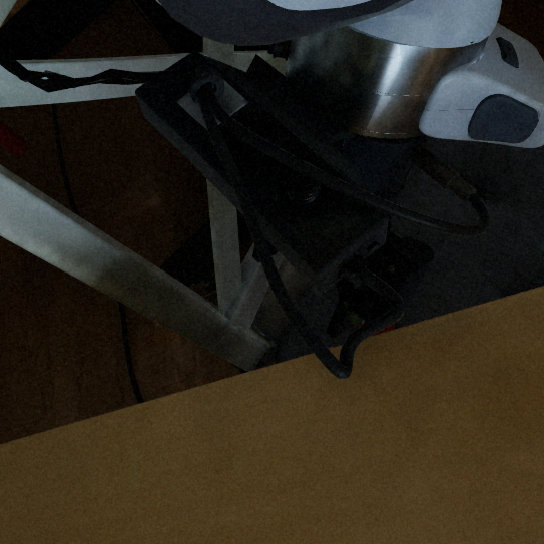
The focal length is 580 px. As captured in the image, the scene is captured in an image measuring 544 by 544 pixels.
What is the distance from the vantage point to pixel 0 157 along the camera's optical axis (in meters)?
1.457

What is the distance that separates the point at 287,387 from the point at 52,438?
13.2cm

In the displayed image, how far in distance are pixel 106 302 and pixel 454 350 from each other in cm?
105.9

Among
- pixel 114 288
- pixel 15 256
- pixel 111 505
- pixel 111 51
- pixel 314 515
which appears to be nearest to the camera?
pixel 314 515

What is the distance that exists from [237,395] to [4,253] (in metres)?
1.247

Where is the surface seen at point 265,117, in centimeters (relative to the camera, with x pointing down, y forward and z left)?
(-6.8, 25.9, 0.3)

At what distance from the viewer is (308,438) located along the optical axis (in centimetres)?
26.1

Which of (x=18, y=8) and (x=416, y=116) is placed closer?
(x=416, y=116)

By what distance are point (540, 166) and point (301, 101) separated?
0.329 meters

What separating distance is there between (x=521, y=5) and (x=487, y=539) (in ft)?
3.725

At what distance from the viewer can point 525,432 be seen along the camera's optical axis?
234 millimetres

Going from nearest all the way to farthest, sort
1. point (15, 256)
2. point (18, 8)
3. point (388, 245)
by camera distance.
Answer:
point (388, 245)
point (18, 8)
point (15, 256)

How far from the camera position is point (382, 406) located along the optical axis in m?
0.254

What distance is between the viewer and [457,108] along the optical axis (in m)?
0.264

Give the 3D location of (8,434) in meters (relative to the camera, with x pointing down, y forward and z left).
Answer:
(0.341, 1.202, 0.554)

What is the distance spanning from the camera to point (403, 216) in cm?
23.2

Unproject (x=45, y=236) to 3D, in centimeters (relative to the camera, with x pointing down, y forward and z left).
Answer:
(-2.2, 35.7, 14.0)

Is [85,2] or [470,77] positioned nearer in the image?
[470,77]

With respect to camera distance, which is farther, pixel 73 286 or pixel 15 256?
pixel 15 256

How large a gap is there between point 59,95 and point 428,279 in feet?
1.142

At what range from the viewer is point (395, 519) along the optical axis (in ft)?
0.786

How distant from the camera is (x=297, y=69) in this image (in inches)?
10.74

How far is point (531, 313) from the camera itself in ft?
0.809
